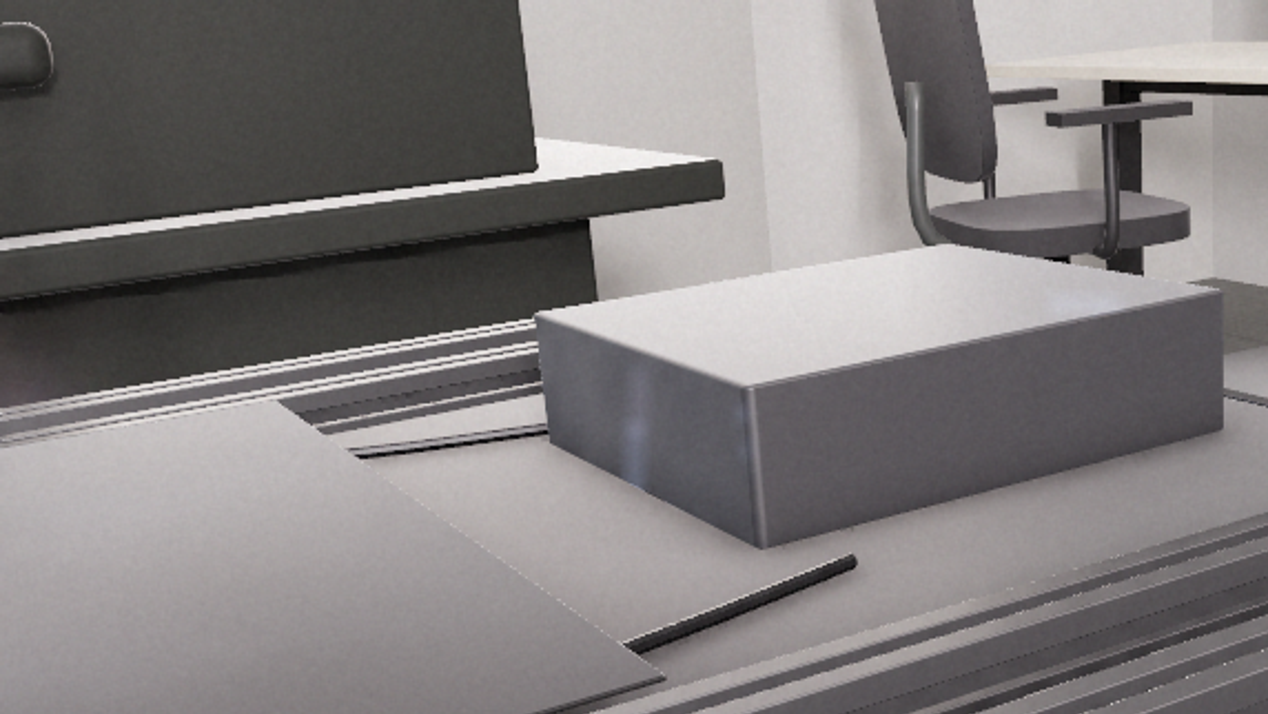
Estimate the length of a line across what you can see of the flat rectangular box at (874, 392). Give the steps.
Real span ≈ 32.9 cm
Edges: (556, 446), (1223, 334)
Apparent span = √((1223 − 556)² + (446 − 334)²) = 676 px
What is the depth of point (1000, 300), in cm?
80.3
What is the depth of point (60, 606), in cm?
60.0
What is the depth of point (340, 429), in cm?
93.2
